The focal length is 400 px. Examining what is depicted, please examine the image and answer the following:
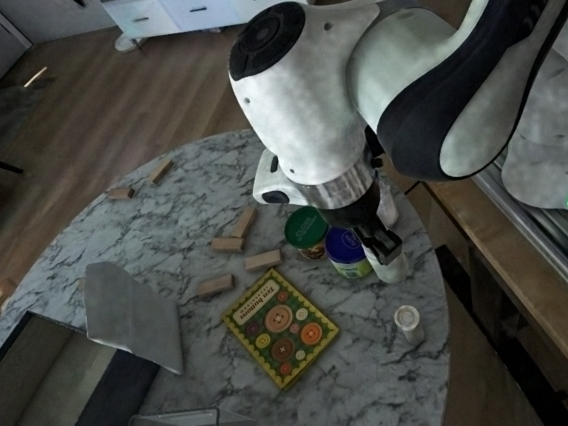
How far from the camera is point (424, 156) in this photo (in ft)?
0.853

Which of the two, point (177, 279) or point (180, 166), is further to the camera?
point (180, 166)

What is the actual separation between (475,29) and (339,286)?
1.817 feet

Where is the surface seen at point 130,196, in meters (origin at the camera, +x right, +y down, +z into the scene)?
(-0.398, -0.044, 1.098)

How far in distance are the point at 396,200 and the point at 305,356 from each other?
1.105ft

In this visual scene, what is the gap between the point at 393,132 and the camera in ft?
0.871

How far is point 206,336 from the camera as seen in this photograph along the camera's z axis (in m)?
0.780

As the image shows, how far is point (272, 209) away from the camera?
88.8 cm

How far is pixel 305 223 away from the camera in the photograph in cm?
74.7

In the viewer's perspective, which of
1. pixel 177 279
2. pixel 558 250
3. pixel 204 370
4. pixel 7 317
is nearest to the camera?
pixel 558 250

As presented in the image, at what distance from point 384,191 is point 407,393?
31.5cm

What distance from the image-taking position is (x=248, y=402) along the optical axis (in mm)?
677

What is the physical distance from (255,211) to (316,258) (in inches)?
7.75

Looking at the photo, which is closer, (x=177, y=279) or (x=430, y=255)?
(x=430, y=255)

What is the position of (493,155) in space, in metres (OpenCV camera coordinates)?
(0.147, -0.040, 0.271)

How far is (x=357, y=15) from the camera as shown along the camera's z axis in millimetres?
296

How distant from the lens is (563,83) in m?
0.471
